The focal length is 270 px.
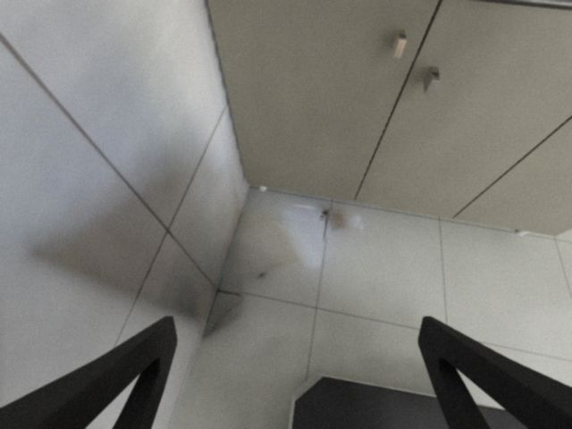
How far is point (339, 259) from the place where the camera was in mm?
1072

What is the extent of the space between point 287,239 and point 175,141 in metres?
0.649

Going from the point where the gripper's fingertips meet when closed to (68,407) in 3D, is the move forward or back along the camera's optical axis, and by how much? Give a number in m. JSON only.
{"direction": "back", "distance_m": 0.053}

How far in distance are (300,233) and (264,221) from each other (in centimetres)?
16.3

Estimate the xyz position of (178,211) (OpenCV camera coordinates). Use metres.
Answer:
(-0.245, -0.007, 0.622)

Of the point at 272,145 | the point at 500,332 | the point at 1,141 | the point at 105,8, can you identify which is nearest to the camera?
the point at 1,141

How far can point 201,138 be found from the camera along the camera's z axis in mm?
670

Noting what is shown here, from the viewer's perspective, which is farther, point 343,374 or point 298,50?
point 343,374

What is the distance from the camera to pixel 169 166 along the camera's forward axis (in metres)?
0.552

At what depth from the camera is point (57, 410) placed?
5.6cm

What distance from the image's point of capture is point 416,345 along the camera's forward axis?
92.9cm

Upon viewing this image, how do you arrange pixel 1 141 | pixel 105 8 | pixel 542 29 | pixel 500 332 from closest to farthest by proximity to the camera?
pixel 1 141, pixel 105 8, pixel 542 29, pixel 500 332

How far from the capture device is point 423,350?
10.9 centimetres

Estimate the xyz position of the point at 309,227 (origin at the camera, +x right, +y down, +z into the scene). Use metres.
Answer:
(0.098, 0.054, 1.137)

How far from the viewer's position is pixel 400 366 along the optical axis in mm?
899

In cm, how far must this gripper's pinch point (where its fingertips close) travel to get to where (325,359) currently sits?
91.7

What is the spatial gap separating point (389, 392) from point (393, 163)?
622 millimetres

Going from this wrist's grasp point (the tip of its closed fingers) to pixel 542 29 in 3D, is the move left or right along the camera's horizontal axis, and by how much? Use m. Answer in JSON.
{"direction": "right", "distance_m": 0.448}

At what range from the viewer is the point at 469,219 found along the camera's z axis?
1.026m

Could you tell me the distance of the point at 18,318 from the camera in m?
0.305

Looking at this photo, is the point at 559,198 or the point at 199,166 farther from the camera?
the point at 559,198

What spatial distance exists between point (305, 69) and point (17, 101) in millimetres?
530

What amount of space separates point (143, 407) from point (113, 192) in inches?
15.79

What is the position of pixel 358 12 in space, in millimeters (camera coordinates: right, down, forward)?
(137, -381, 515)

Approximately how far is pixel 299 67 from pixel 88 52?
0.431m

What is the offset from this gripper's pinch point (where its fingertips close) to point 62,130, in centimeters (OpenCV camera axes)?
(-26.4, -14.4, 20.6)
